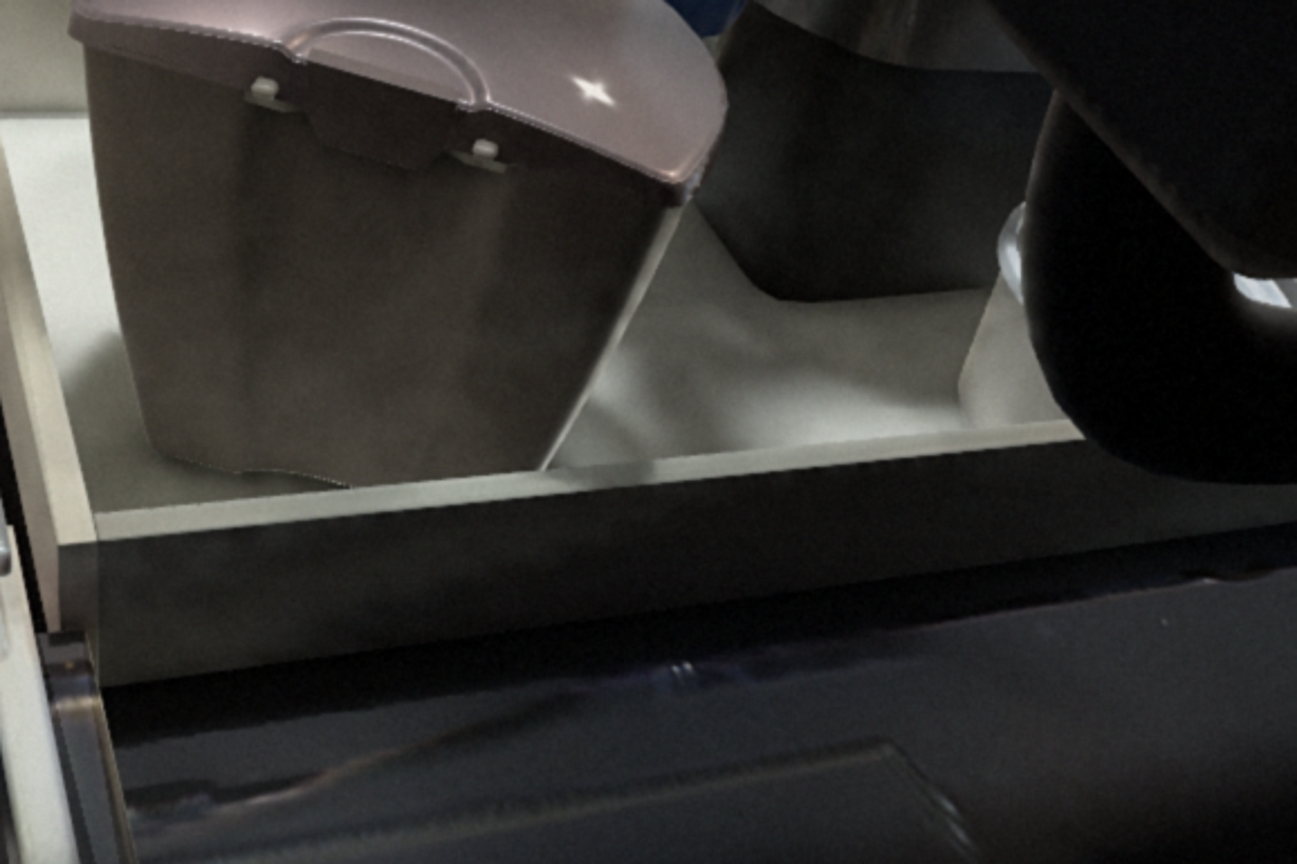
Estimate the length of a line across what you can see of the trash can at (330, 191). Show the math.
Actual size ≈ 26.5 cm
Edge pixels: (97, 191), (695, 191)
Size in pixels = 695 - 97 = 598 px
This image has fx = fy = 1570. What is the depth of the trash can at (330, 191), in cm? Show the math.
Distance = focal length · actual size / size in pixels = 1570 · 26.5 / 598 = 69.6 cm
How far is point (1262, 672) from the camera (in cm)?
92.0
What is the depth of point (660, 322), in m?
0.993
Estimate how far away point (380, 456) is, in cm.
80.7
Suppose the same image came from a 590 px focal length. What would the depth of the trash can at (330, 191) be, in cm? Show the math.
Distance = focal length · actual size / size in pixels = 590 · 26.5 / 598 = 26.1 cm
